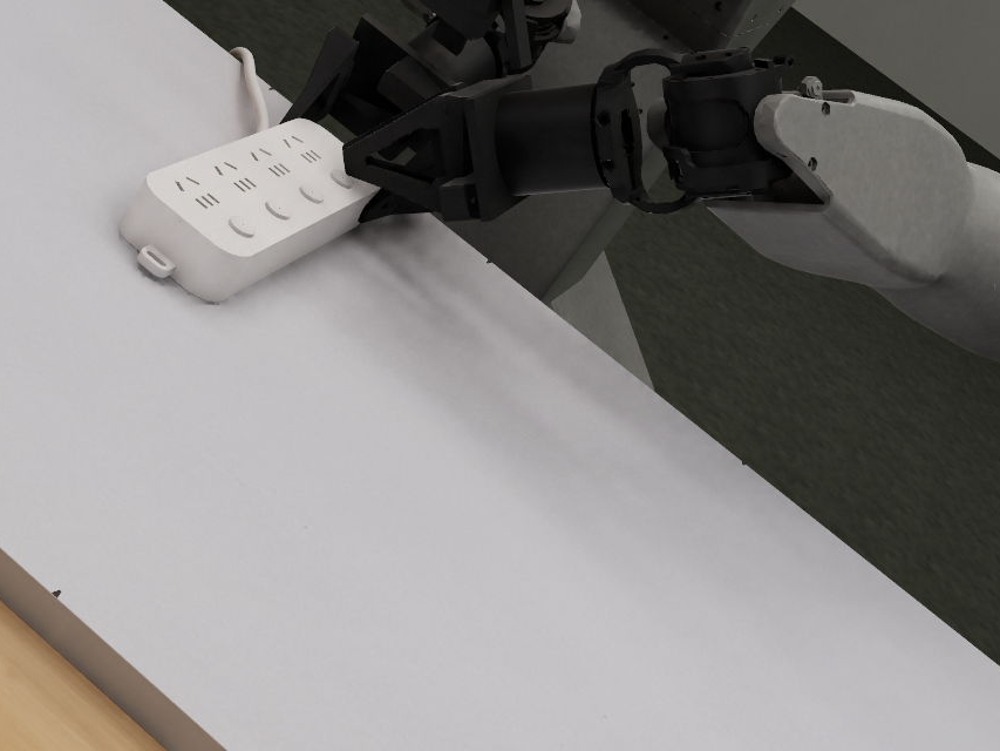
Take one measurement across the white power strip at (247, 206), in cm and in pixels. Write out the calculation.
True size: about 7.4 cm
Opposite edges: (215, 148), (281, 267)
Size in pixels = sqrt((281 - 215)^2 + (267 - 148)^2) = 136 px
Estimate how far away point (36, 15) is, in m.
0.990
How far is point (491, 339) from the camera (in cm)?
97.8
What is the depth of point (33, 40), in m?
0.961
